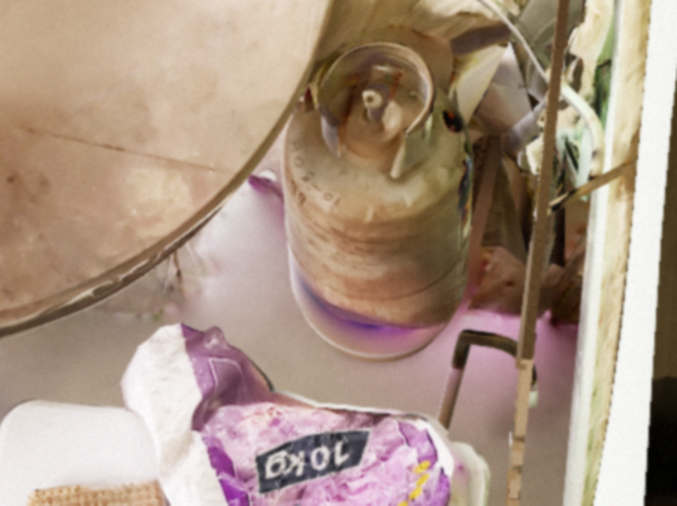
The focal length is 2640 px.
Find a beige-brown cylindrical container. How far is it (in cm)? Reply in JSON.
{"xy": [365, 230], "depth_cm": 421.2}
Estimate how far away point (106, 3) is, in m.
4.158
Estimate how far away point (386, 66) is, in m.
4.215
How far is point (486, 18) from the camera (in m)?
4.195
